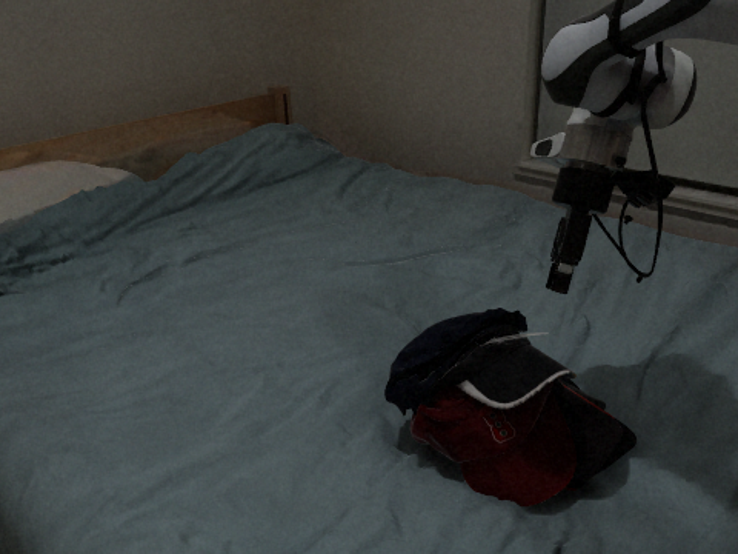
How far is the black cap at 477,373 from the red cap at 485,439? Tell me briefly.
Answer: Best guess: 3.4 in.
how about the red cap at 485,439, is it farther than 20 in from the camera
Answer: Yes.
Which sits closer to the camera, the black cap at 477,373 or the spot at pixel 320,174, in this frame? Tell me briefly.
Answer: the black cap at 477,373
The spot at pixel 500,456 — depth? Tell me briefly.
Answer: The camera is 34.7 in from the spot at pixel 500,456.
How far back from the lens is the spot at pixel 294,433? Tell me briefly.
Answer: 41.1 in.
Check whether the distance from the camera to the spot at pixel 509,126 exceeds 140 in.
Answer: No.
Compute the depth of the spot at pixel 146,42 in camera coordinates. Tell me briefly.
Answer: The spot at pixel 146,42 sits about 92.4 in away.
